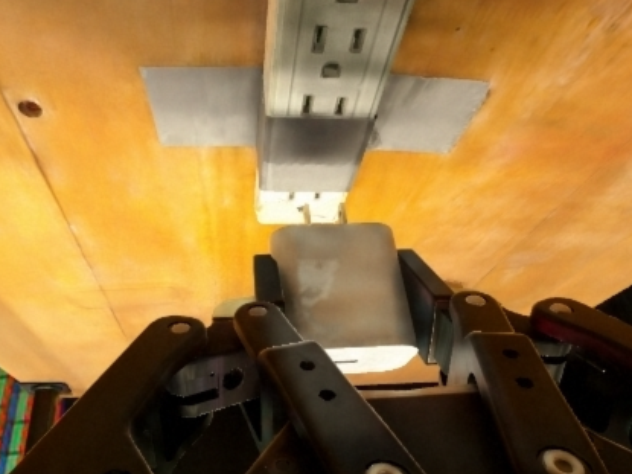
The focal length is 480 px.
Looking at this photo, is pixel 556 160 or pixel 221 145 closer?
pixel 221 145

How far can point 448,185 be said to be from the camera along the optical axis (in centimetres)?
29.0

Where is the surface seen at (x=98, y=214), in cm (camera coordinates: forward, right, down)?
(27.2, -12.7, -1.3)

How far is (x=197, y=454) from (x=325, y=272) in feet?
1.954

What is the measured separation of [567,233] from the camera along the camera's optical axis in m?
0.359

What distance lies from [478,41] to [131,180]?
0.577ft

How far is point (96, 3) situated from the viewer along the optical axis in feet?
0.549

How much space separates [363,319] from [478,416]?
0.056 meters

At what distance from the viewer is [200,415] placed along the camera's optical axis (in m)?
0.113

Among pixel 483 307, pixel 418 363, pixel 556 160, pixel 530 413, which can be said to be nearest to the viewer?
pixel 530 413

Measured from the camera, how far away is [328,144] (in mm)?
202

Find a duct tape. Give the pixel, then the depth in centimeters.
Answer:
(440, 113), 23.6 centimeters

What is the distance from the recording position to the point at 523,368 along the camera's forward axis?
0.091 meters

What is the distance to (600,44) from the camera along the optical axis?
21.5cm

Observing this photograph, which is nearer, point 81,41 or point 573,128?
point 81,41

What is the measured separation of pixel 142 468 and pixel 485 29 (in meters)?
0.197

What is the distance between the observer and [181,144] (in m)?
0.231

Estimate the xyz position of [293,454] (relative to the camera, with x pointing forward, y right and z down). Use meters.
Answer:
(0.078, -0.004, 0.036)
